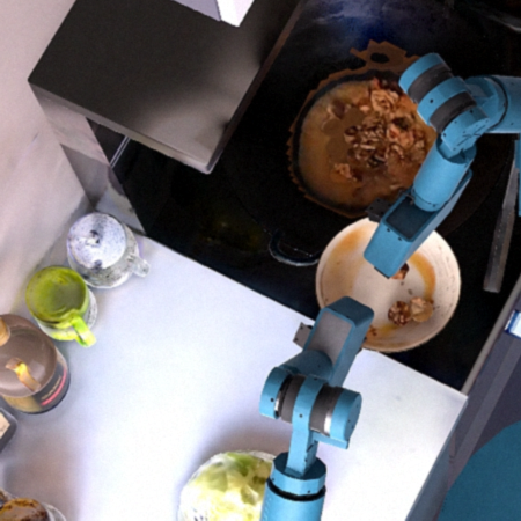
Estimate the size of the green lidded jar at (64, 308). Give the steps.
Physical span ≈ 12.4 cm
Edges: (40, 271), (90, 346)
Apparent span = √((90 − 40)² + (346 − 271)²) = 90 px
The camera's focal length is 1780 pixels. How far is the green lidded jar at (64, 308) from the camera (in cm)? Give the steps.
Depth = focal length × physical span / apparent span = 1780 × 12.4 / 90 = 245.2 cm
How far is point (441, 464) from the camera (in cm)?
277.8
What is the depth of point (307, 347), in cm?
209.9
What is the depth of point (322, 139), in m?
2.488
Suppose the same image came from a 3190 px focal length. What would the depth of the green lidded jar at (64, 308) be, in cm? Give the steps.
Depth = focal length × physical span / apparent span = 3190 × 12.4 / 90 = 439.5 cm
